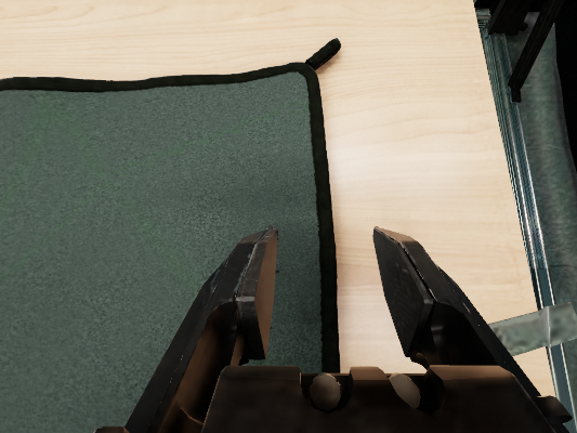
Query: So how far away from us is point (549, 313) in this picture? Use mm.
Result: 126 mm
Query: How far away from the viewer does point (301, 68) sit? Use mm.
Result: 163 mm
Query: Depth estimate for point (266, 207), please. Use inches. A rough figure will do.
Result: 6 in
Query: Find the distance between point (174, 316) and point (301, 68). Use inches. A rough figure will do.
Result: 8 in
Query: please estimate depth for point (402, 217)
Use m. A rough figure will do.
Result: 0.14 m
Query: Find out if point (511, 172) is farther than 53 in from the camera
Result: no
